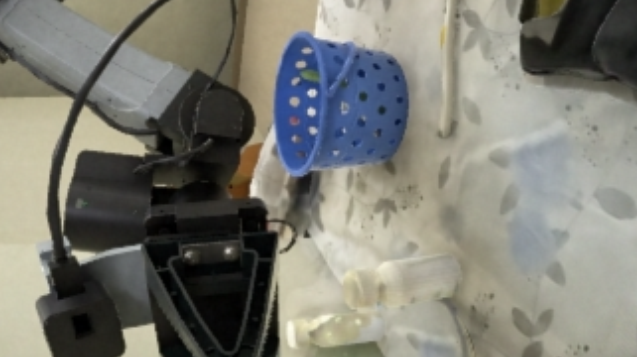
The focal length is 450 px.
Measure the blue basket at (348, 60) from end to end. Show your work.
Physical span ≈ 12.3 cm
Edges: (341, 44), (341, 166)
Span in pixels = 166 − 44 = 122 px
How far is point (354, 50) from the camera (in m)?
0.416
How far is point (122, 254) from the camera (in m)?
0.239
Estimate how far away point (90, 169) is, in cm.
30.1
